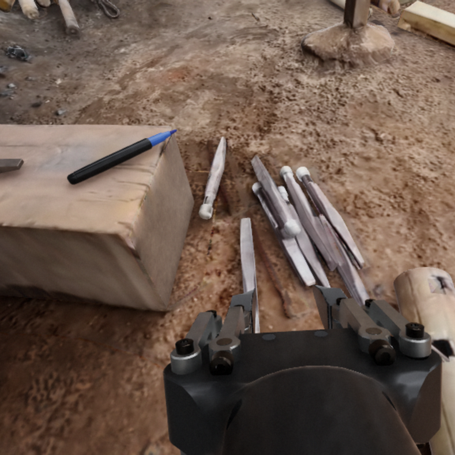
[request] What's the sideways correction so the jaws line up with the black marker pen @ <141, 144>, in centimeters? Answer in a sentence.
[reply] For the fingers to line up with the black marker pen @ <141, 144>, the hand should shift 15.8 cm left.
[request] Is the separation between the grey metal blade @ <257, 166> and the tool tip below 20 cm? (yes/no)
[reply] No.
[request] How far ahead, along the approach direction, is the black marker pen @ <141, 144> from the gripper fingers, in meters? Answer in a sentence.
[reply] Looking down the gripper's axis, the fingertips are behind the black marker pen @ <141, 144> by 0.203 m.
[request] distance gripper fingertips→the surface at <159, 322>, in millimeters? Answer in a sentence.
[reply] From the fingertips, the distance to the surface at <159, 322> comes to 258 mm.
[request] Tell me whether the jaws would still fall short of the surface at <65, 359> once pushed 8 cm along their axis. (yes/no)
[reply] Yes.
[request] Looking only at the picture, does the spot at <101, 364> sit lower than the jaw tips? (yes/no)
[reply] Yes.
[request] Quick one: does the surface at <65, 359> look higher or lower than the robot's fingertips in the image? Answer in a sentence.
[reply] The surface at <65, 359> is lower in the image.
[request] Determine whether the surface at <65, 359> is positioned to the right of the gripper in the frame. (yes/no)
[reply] No.
